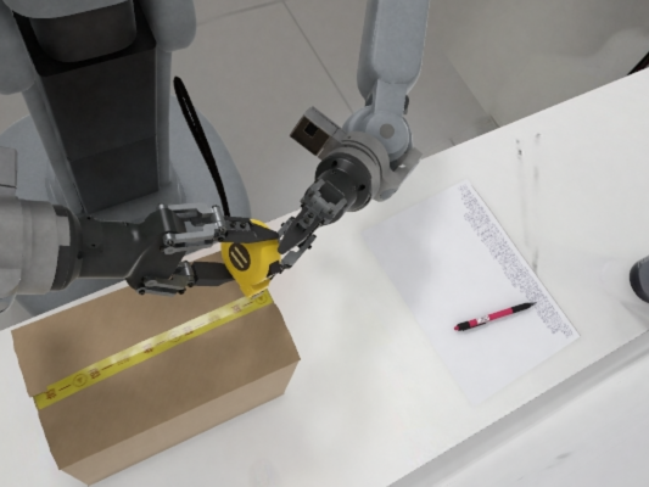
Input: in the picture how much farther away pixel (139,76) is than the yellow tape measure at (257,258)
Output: Roughly 32.2 cm
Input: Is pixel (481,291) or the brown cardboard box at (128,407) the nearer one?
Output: The brown cardboard box at (128,407)
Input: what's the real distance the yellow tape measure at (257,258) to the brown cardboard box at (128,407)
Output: Roughly 21.1 cm
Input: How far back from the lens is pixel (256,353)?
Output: Roughly 72.7 cm
